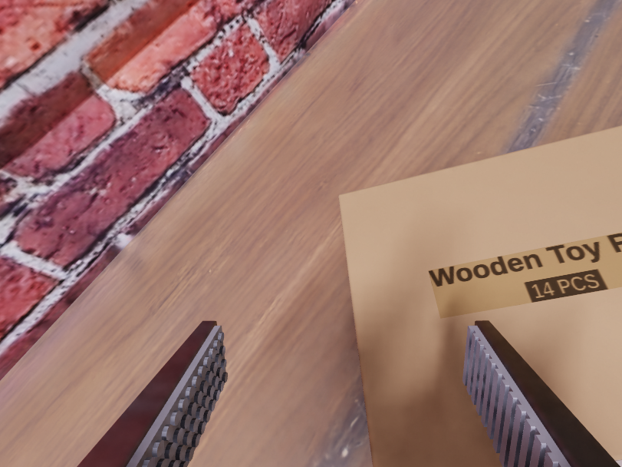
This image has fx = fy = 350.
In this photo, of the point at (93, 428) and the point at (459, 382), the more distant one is the point at (93, 428).
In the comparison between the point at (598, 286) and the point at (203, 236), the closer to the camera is the point at (598, 286).
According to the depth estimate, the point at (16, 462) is 11.7in from the camera.
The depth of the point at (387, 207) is 7.9in.
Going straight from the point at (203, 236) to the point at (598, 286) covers 11.6in.
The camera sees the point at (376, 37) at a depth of 14.7in.
